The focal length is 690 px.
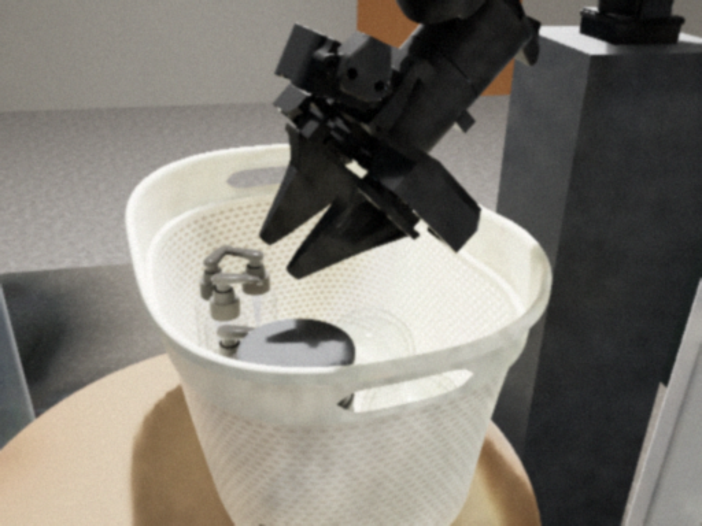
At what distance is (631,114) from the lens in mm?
563

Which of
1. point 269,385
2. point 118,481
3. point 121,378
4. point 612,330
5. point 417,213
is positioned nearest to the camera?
point 417,213

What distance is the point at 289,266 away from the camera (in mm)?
413

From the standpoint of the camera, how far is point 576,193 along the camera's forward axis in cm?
58.7

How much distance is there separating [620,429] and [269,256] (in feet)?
1.35

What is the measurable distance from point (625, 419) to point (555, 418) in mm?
82

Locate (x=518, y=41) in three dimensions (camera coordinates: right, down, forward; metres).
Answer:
(0.101, -0.133, 0.415)

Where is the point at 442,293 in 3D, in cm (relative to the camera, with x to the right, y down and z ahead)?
(8.4, 2.8, 63.6)

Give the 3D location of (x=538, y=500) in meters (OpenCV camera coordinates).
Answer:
(0.205, 0.260, 0.755)

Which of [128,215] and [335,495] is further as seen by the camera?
[128,215]

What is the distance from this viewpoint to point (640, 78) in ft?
1.80

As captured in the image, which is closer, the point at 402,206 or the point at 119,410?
the point at 402,206

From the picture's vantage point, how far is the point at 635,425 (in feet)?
2.40

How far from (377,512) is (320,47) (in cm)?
31.0

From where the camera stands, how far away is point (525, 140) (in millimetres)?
657

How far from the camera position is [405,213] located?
39.3 cm

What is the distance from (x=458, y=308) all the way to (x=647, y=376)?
23.7 cm

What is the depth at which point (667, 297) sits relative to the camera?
2.160 feet

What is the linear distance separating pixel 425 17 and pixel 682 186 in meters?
0.34

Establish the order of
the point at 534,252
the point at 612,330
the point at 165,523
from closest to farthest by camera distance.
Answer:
the point at 534,252
the point at 165,523
the point at 612,330

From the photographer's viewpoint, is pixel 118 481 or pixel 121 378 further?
pixel 121 378

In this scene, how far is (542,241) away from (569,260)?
3.3 centimetres

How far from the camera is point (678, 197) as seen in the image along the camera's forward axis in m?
0.61
